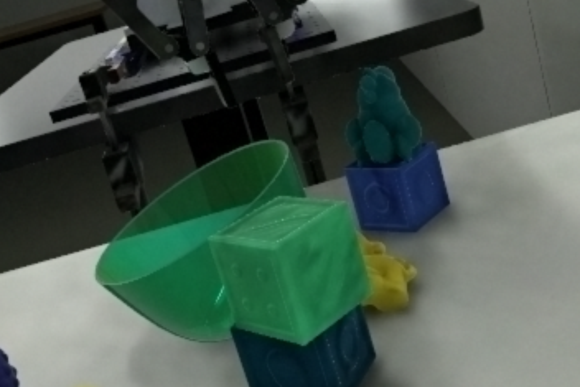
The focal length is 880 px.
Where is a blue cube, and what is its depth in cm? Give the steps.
Pixel: (411, 190)
Endpoints: (354, 205), (444, 180)
Size in the image = √((444 − 354)² + (205 − 180)²) = 93 px
Physical size ≈ 7.4 cm
Distance = focal length × physical size ÷ size in the image = 880 × 7.4 ÷ 93 = 70.0 cm
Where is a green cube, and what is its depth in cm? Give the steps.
Pixel: (262, 257)
Endpoints: (226, 292), (360, 247)
Size in the image = √((360 − 226)² + (292 − 247)²) = 141 px
Physical size ≈ 7.4 cm
Distance = focal length × physical size ÷ size in the image = 880 × 7.4 ÷ 141 = 46.2 cm
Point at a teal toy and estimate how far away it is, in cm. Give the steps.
Pixel: (386, 114)
Endpoints: (374, 69), (388, 164)
Size in the image = √((388 − 374)² + (164 − 69)²) = 96 px
Physical size ≈ 7.2 cm
Distance = focal length × physical size ÷ size in the image = 880 × 7.2 ÷ 96 = 66.0 cm
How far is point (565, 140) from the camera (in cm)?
77.3
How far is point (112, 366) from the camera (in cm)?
59.3
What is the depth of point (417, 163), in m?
0.67
